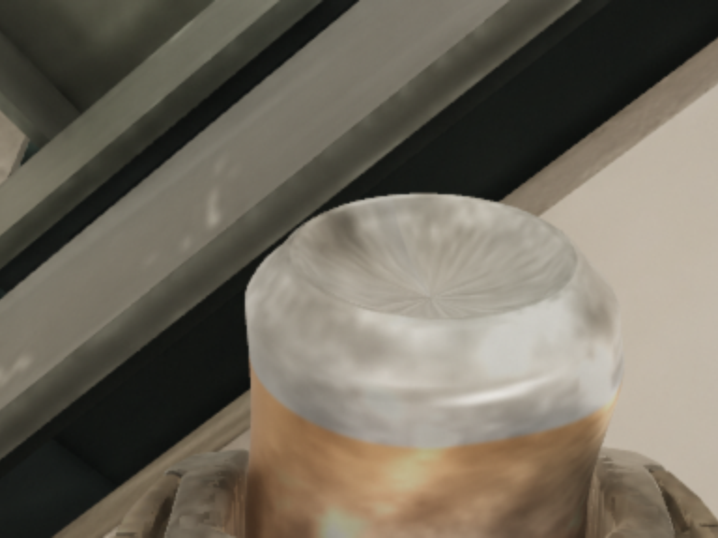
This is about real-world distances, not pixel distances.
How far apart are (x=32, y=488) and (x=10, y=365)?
11.9 centimetres

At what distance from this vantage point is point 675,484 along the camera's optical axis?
0.517 ft

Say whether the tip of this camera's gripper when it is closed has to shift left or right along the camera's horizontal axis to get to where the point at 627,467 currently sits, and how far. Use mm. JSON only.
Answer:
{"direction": "right", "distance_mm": 35}

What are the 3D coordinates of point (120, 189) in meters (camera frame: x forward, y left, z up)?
(0.598, 0.153, 0.051)

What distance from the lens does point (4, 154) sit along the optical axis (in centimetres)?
109.5

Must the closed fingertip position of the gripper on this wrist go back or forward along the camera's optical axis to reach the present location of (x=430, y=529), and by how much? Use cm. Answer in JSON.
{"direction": "back", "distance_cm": 4.1}

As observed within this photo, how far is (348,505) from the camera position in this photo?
0.14 metres

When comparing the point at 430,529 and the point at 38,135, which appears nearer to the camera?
the point at 430,529

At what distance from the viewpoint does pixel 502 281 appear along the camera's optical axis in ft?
0.50

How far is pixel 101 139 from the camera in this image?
584 mm

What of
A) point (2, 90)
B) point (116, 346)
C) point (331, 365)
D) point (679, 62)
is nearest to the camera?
point (331, 365)

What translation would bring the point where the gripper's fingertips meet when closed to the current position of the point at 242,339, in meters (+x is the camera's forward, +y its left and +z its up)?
(0.336, 0.076, 0.002)

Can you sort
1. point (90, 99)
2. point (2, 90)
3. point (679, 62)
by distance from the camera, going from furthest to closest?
point (90, 99), point (2, 90), point (679, 62)

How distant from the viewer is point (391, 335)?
12.8cm

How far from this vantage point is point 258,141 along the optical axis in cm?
39.4

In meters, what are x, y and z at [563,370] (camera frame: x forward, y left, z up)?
(0.130, -0.029, -0.014)

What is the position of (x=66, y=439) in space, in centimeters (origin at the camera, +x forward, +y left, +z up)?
(53.6, 16.8, -9.8)

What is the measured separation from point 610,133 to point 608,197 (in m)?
0.02

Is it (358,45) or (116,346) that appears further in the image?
(358,45)

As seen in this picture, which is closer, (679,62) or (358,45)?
(358,45)

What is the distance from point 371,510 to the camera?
143 mm

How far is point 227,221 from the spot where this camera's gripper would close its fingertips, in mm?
188

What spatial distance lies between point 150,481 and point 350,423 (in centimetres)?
16.9

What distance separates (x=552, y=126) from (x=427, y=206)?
343mm

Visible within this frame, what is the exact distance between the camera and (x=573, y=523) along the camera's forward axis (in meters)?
0.16

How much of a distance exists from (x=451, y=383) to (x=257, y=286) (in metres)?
0.04

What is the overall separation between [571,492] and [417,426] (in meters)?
0.04
